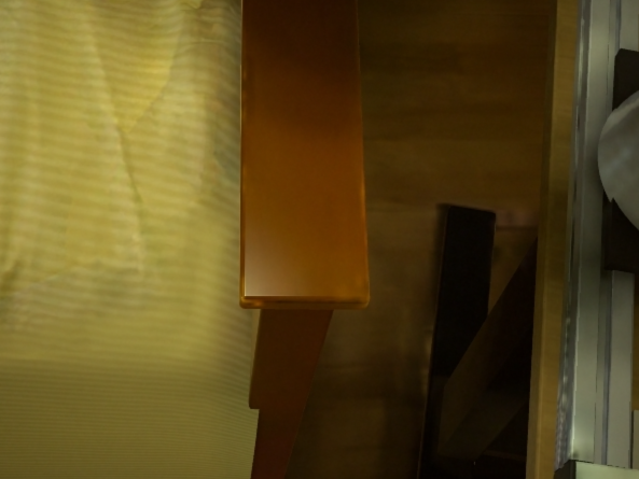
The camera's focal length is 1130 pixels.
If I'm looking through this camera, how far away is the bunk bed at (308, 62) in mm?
approximately 613 mm
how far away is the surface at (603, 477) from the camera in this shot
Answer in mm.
approximately 682 mm
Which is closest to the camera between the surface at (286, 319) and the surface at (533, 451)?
the surface at (286, 319)
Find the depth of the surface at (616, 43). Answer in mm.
approximately 835 mm
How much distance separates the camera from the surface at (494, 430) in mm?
approximately 1243 mm
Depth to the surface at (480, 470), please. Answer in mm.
approximately 1452 mm
